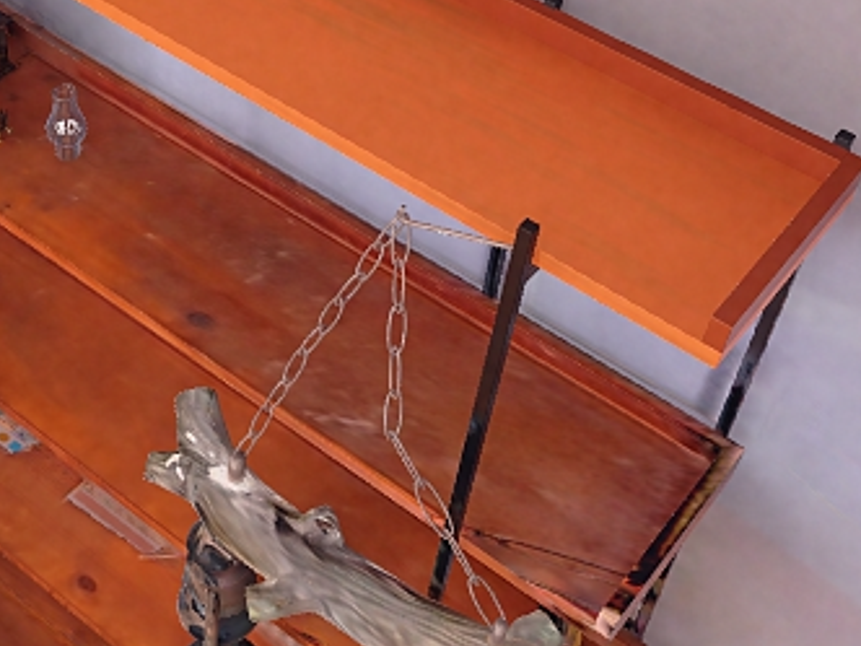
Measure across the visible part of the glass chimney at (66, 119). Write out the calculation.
Actual size ≈ 9.6 cm
Edge pixels: (66, 86), (66, 160)
Size in pixels = 160 - 86 = 74 px
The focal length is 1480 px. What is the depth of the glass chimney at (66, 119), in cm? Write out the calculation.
Distance from the camera = focal length · actual size / size in pixels = 1480 · 9.6 / 74 = 192.0 cm
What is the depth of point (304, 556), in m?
1.519
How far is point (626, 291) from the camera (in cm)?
118.0
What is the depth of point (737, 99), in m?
1.315
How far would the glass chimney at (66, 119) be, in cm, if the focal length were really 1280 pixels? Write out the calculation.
Distance from the camera = focal length · actual size / size in pixels = 1280 · 9.6 / 74 = 166.1 cm
